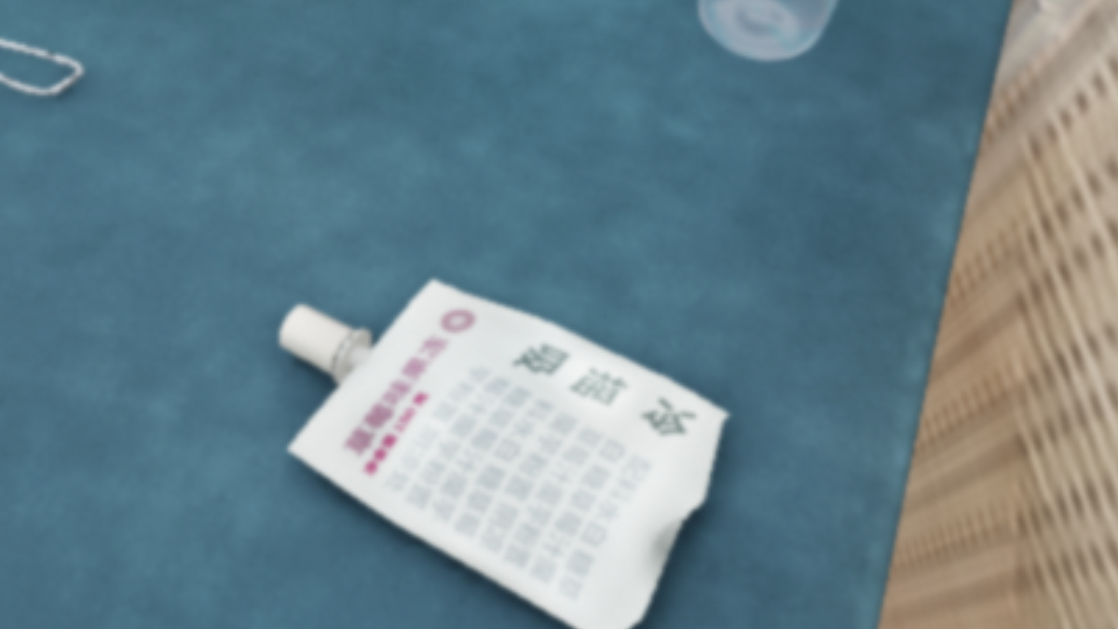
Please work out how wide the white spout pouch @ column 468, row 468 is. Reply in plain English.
81 mm, roughly.

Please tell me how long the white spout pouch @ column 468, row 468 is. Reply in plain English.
I'd guess 118 mm.

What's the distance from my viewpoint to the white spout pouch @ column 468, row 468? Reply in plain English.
Depth: 227 mm.

